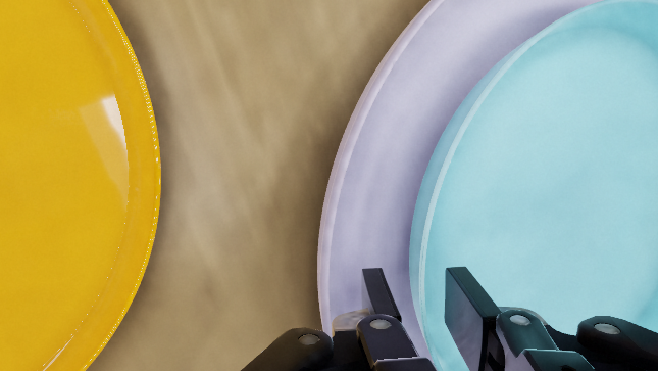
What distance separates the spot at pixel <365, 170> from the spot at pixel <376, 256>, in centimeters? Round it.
3cm

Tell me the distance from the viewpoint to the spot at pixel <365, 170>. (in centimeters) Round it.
18cm

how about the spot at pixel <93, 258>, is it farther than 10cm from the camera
yes

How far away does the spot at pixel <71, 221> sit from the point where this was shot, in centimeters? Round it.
14cm

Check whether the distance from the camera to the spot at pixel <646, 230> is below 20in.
yes

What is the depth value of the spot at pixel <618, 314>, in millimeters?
255mm

